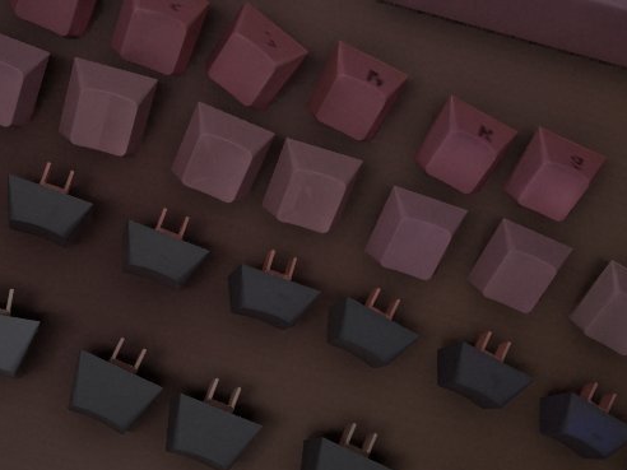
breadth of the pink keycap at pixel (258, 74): 1.8 cm
